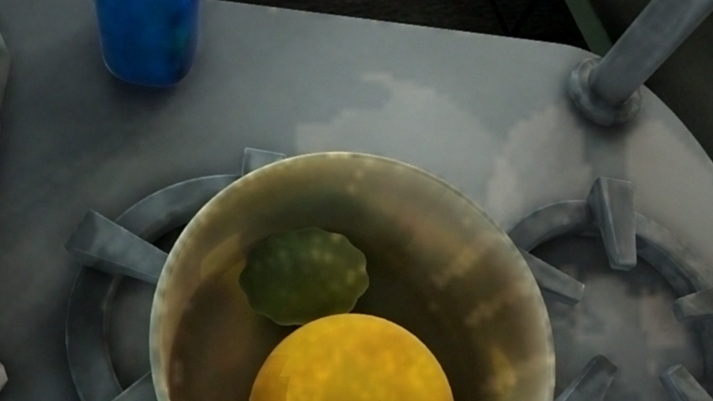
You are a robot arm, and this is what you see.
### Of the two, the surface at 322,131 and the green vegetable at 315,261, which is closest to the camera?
the green vegetable at 315,261

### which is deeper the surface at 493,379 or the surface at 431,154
the surface at 431,154

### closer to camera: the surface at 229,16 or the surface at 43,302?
the surface at 43,302

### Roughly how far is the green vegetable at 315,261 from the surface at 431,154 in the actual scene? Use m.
~0.137 meters

